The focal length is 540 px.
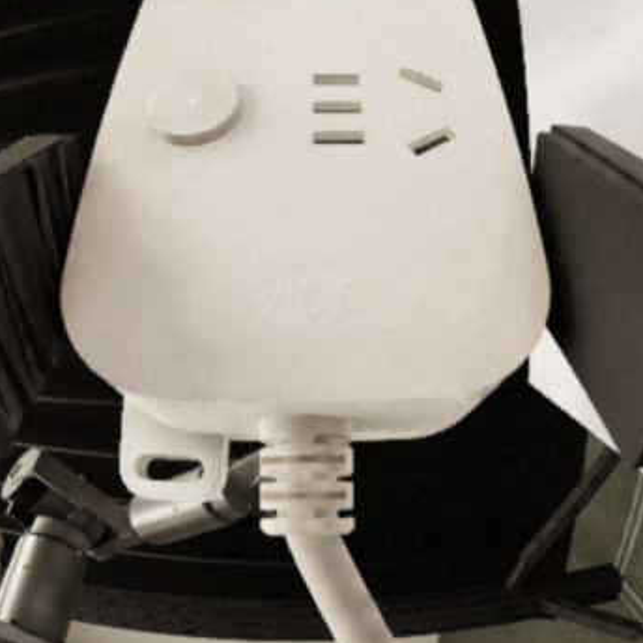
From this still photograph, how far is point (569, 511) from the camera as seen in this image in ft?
3.836

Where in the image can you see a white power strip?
[271,204]

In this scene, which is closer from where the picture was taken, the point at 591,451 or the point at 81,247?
the point at 81,247

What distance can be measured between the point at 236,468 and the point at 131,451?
1.407ft

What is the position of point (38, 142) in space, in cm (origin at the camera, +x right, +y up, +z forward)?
(-4.3, 2.6, 7.1)

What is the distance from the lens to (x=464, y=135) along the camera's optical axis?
7.7 centimetres

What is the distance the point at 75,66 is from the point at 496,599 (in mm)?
1861

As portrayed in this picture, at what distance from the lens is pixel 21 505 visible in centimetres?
52.1

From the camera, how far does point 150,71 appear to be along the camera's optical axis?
0.271 ft

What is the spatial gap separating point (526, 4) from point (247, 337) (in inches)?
14.79

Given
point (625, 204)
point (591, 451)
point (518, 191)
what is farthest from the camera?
point (591, 451)

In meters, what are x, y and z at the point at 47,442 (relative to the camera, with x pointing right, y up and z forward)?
(-0.904, -0.425, 1.613)

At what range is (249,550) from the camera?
1644 mm

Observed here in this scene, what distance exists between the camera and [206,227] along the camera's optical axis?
0.234ft

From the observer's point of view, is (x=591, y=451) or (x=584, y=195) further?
(x=591, y=451)

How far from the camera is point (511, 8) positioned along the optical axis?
120.5cm

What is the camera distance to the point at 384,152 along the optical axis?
0.076 meters

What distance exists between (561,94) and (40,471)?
0.592 meters
